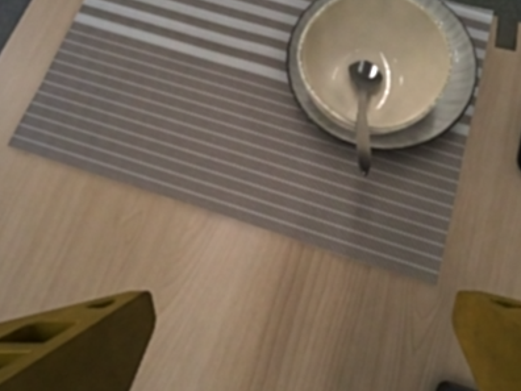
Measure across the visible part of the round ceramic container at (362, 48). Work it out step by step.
True size ≈ 12.1 cm
Edge pixels: (322, 7), (427, 113)
Size in pixels = √((427 - 322)² + (113 - 7)²) = 149 px
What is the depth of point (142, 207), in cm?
28.3
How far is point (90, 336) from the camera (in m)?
0.065
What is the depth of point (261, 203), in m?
0.282
